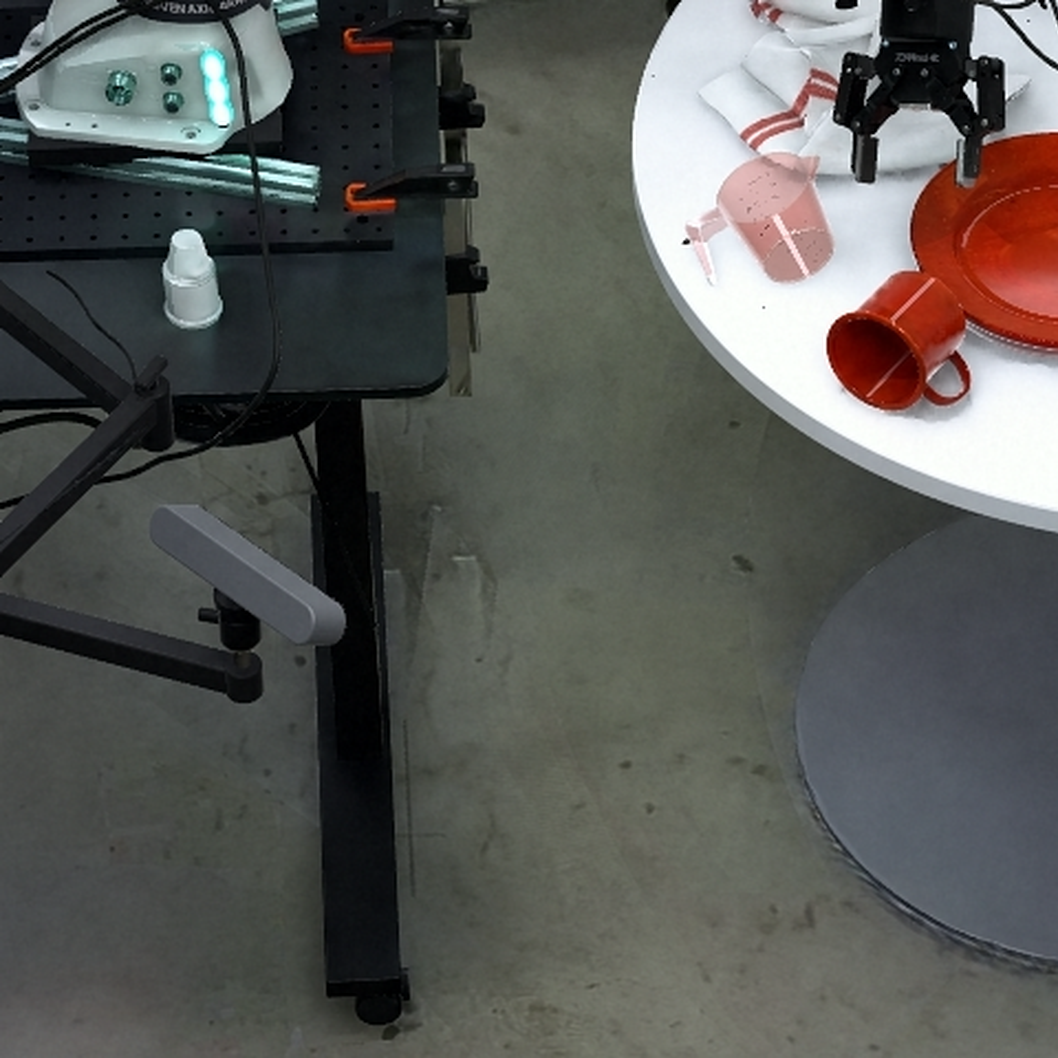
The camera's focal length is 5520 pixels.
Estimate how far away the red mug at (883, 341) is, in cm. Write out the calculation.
Actual size ~ 11.3 cm
Endpoints: (827, 344), (965, 337)
Size in the image = sqrt((965 - 827)**2 + (344 - 337)**2) = 138 px
Depth = focal length * actual size / size in the image = 5520 * 11.3 / 138 = 452.0 cm
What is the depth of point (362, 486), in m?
4.802
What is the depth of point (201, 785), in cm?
511.2
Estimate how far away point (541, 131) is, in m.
5.785
